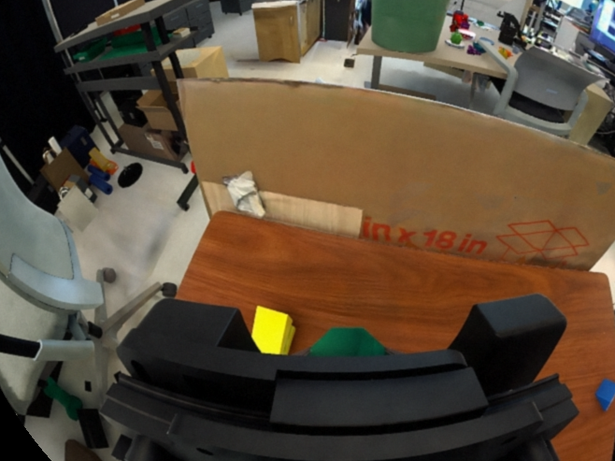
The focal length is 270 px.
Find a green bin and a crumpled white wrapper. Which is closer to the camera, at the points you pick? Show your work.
Green bin: pixel (405, 16), depth ≈ 90.6 cm
Crumpled white wrapper: pixel (245, 189), depth ≈ 31.7 cm
Depths: 31.7 < 90.6
Answer: crumpled white wrapper
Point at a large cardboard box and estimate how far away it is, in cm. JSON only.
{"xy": [499, 214], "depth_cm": 27.6}
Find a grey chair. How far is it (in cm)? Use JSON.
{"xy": [52, 287], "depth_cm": 32.2}
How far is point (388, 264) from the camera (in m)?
0.296
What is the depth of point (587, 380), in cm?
19.0
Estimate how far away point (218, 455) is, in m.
0.021
